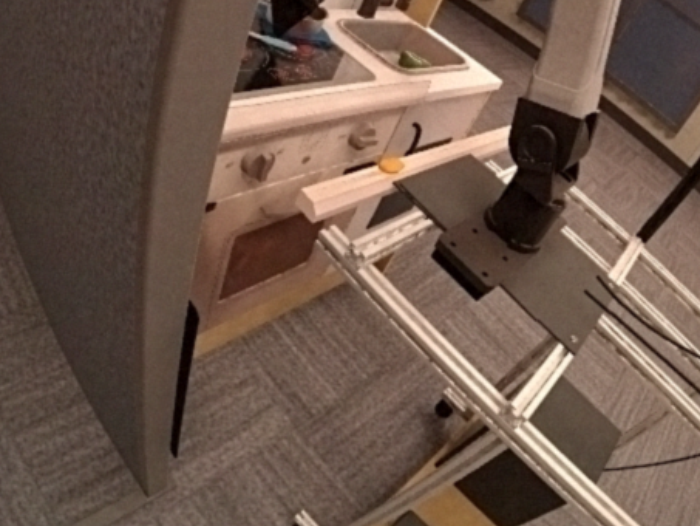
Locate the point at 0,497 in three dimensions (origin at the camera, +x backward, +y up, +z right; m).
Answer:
(-0.665, -0.427, -0.606)

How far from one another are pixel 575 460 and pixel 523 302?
43.0cm

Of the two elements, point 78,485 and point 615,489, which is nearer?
point 78,485

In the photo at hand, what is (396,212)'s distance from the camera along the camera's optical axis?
101.9 centimetres

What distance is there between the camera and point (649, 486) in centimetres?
113.8

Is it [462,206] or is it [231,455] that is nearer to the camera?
[462,206]

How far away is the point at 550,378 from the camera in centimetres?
41.0

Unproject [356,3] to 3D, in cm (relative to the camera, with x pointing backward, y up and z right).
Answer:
(-85.9, 48.8, 0.6)

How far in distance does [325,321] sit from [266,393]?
25.2 cm

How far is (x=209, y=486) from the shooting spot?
842 millimetres

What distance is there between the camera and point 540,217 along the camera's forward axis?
445 mm

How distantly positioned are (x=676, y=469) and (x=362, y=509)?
998 mm

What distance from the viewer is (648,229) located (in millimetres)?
639

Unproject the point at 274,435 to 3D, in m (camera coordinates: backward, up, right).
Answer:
(-0.958, -0.346, -0.153)

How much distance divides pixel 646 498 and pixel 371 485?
0.80 m

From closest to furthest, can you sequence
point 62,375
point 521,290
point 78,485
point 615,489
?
point 521,290, point 78,485, point 62,375, point 615,489

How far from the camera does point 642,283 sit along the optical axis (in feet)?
5.95

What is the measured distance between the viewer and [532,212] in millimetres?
444

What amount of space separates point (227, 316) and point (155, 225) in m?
0.56

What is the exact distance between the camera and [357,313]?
124.2 cm

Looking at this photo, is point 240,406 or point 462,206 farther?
point 240,406

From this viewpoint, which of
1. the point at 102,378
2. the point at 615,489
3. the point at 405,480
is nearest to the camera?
the point at 102,378

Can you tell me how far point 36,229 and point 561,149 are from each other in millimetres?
720
